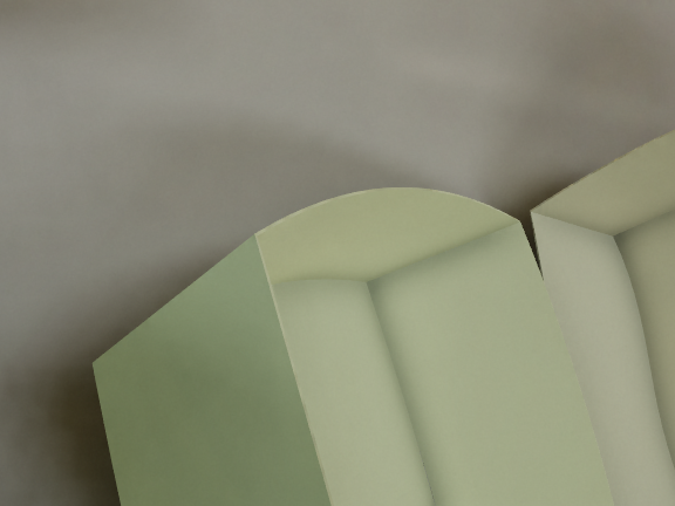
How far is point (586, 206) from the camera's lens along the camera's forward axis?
0.741ft

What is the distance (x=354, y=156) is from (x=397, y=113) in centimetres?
1.8

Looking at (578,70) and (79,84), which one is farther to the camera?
(578,70)

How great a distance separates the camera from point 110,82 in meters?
0.213

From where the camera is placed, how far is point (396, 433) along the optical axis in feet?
0.722

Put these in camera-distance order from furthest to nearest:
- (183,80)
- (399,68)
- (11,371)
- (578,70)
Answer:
1. (578,70)
2. (399,68)
3. (183,80)
4. (11,371)

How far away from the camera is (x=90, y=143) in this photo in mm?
209

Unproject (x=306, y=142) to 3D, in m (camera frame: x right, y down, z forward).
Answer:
(-0.008, -0.027, 0.231)

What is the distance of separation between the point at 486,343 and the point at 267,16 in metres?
0.095

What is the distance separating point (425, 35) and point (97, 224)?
102 mm

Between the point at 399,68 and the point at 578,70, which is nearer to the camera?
the point at 399,68

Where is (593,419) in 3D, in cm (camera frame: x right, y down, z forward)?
(6.1, 4.0, 22.6)

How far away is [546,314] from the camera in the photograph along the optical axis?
0.216 metres

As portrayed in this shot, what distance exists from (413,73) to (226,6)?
0.169ft

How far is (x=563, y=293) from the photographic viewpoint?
0.228m

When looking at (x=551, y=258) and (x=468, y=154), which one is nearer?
(x=551, y=258)

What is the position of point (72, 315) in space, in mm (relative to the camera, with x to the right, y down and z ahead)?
(-56, 13, 200)

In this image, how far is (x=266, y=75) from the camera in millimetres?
230

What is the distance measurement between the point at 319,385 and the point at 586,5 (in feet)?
0.487

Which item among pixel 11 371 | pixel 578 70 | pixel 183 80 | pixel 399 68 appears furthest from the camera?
pixel 578 70

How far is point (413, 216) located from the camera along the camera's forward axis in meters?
0.187

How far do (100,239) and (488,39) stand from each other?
12.1cm

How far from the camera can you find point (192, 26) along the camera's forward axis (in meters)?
0.224
